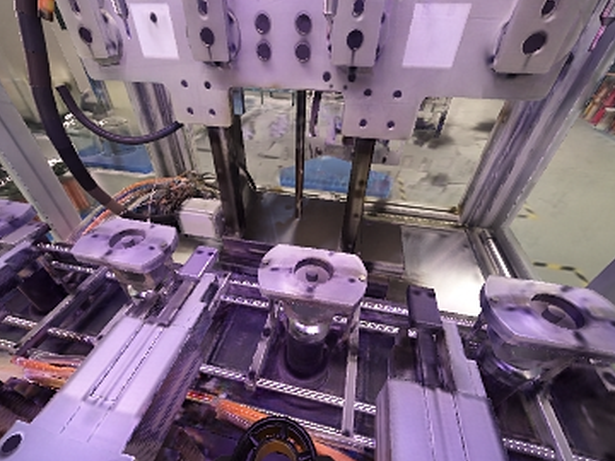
### Which is farther out, the point at [497, 0] or the point at [282, 79]? Use a full sentence.
Comparing how far the point at [497, 0] and the point at [282, 79] are from the camera, the farther is the point at [282, 79].

### depth from camera for the point at [76, 458]
Use a full sentence.
The distance between the lens and the point at [76, 458] is 10.0 cm.

### Work out how far the point at [205, 427] is from the camera's viewpoint. Use a full sentence.
The point at [205, 427] appears at a camera distance of 23.8 cm.

### In the actual world, the point at [339, 53] is how far from the point at [327, 407]? Use a full sentence.
The point at [327, 407] lies at a distance from the point at [339, 53] of about 35.3 cm.

### I'd like the distance from the camera to the point at [316, 16]. Use a full sentence.
From the lens, the point at [316, 16] is about 29.7 cm away.

### Estimate the distance between the camera and the point at [339, 53]. Use a full sentence.
The distance between the lens and the point at [339, 53] is 29.3 cm.

### Distance, the point at [205, 427] to the point at [316, 16]? Use a full sentence.
The direct distance between the point at [205, 427] and the point at [316, 16] works out to 41.9 cm.

### How far do you reckon the point at [497, 0] is from the point at [76, 458]? Use a full sentence.
From the point at [497, 0] to the point at [76, 458] it is 43.1 cm.

